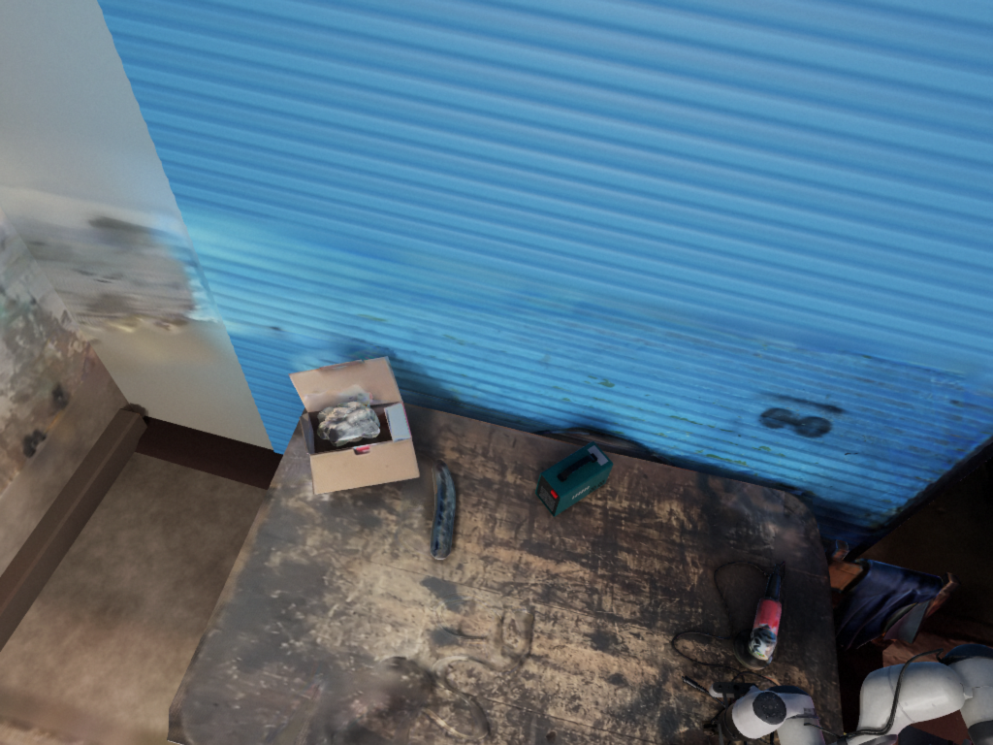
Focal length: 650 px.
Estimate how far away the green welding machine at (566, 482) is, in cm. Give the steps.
Real size ≈ 26.7 cm
Endpoints: (540, 499), (606, 456)
Size in pixels = sqrt((606 - 540)^2 + (499 - 456)^2) = 79 px
Depth = focal length * real size / size in pixels = 650 * 26.7 / 79 = 219.7 cm
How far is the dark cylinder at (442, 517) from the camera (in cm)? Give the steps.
Real size ≈ 32.7 cm
Endpoints: (441, 559), (444, 462)
Size in pixels = sqrt((444 - 441)^2 + (559 - 462)^2) = 97 px
Depth = focal length * real size / size in pixels = 650 * 32.7 / 97 = 219.1 cm
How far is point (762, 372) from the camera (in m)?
1.954
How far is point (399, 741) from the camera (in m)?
1.748
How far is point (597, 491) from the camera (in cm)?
224.7
